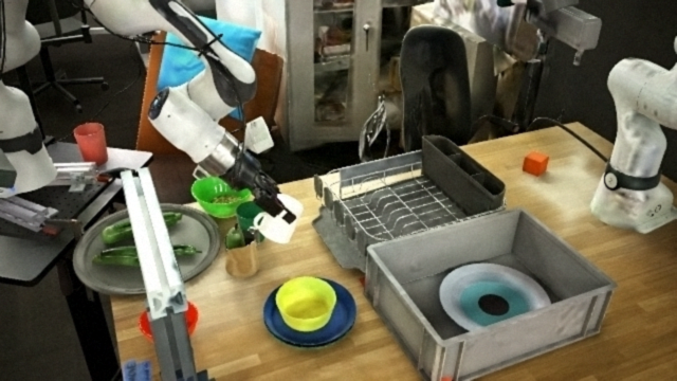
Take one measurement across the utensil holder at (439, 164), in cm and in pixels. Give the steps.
True size: about 12.2 cm
Edges: (443, 194), (472, 157)
Size in the image = sqrt((472 - 443)^2 + (194 - 157)^2) = 47 px
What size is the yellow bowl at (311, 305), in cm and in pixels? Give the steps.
True size: about 11.6 cm
Edges: (277, 304), (335, 304)
Size in the image = 335 - 277 = 58 px
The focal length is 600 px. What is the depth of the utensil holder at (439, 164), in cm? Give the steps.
Depth = focal length * true size / size in the image = 600 * 12.2 / 47 = 155.7 cm
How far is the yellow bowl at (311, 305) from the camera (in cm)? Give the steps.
Depth = focal length * true size / size in the image = 600 * 11.6 / 58 = 120.0 cm
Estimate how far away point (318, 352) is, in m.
1.153
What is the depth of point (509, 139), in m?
1.904
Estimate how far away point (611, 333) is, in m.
1.203
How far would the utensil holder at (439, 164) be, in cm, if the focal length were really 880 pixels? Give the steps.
Depth = focal length * true size / size in the image = 880 * 12.2 / 47 = 228.4 cm
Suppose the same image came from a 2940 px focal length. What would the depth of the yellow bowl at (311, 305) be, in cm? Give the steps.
Depth = focal length * true size / size in the image = 2940 * 11.6 / 58 = 588.0 cm
